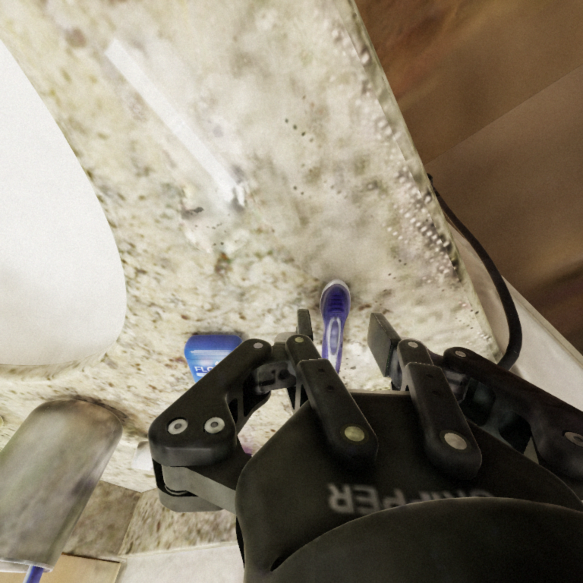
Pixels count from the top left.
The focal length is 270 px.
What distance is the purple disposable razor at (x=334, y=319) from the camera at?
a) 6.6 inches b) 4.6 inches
a) 6.6 inches

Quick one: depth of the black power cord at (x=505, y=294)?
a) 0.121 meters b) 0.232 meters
b) 0.232 meters

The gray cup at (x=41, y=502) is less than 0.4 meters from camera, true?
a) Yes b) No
a) Yes

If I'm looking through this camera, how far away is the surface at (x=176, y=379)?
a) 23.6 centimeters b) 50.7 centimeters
a) 23.6 centimeters

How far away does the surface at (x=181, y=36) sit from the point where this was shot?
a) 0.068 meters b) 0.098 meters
b) 0.098 meters

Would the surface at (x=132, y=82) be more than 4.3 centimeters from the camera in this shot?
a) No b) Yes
b) Yes

